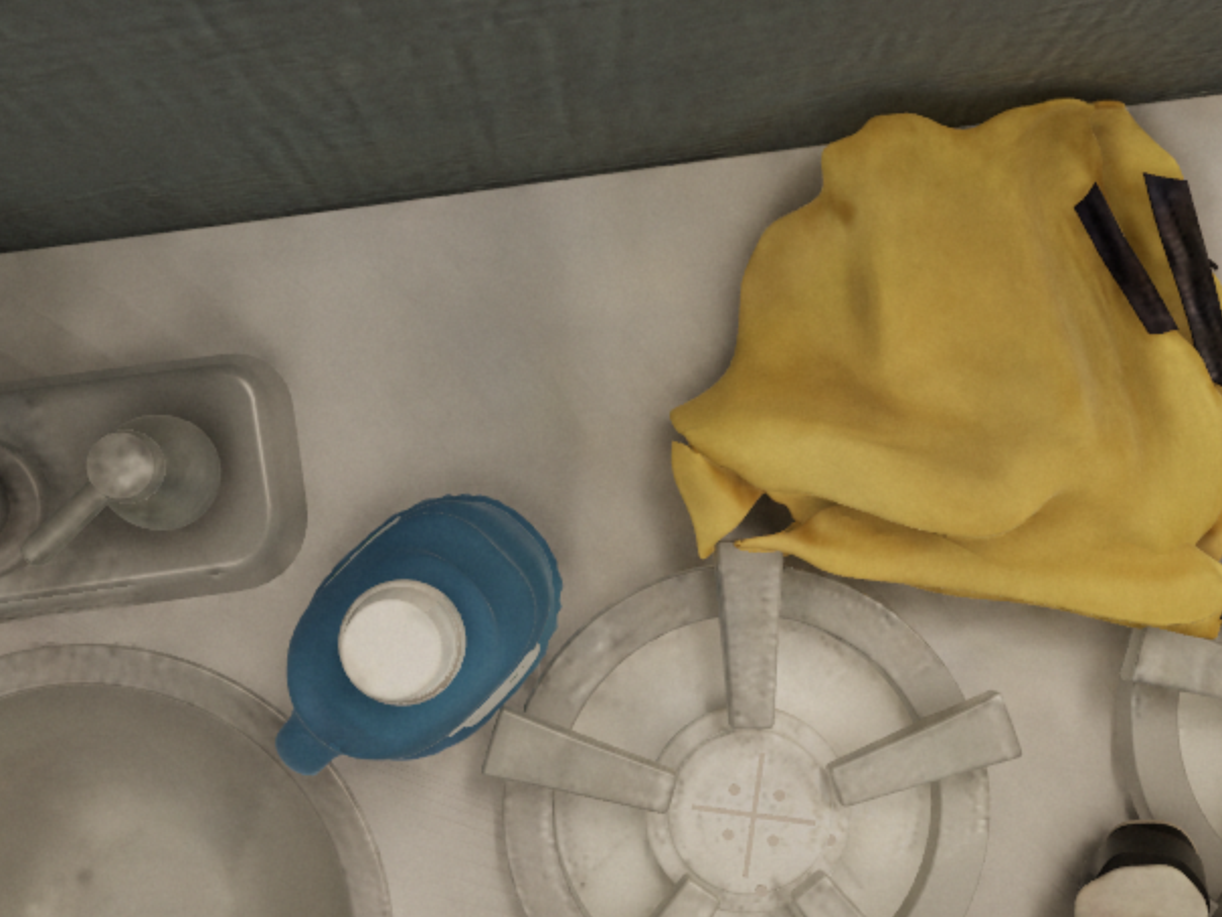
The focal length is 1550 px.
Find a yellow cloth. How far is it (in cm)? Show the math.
Pixel: (1083, 432)
Edge pixels: (940, 592), (1018, 107)
Span in the image = √((1018 - 940)² + (592 - 107)²) = 491 px
True span ≈ 12.3 cm
Distance from the camera = focal length · true span / span in the image = 1550 · 12.3 / 491 = 38.8 cm
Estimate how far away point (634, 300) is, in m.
0.416
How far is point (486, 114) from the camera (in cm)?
34.8
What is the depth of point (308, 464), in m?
0.412
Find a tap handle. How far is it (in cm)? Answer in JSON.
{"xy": [179, 468], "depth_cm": 36.8}
